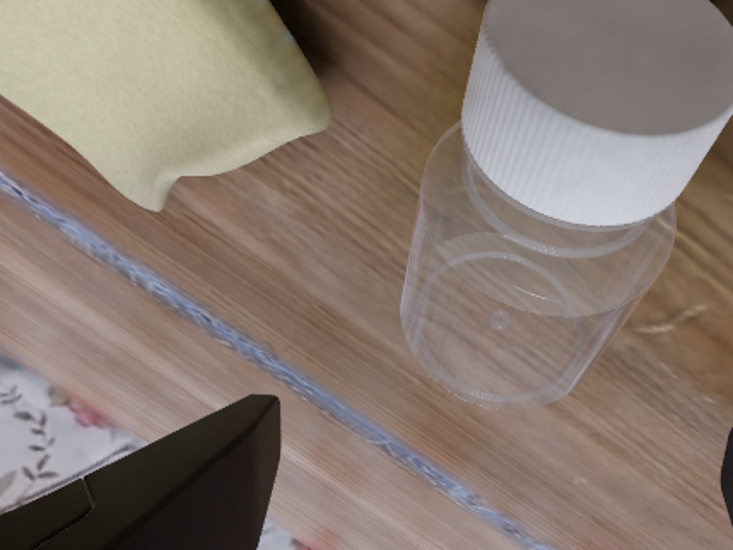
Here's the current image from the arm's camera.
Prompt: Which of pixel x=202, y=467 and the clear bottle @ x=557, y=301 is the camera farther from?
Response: the clear bottle @ x=557, y=301

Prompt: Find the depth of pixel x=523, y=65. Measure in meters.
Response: 0.098 m

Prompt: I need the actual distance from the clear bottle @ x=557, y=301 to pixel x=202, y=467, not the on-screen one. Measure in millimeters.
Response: 62 mm

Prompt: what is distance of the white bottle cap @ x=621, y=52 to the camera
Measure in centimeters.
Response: 10.0 cm

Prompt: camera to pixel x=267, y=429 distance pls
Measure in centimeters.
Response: 10.2 cm

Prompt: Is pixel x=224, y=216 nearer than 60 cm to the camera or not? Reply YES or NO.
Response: YES

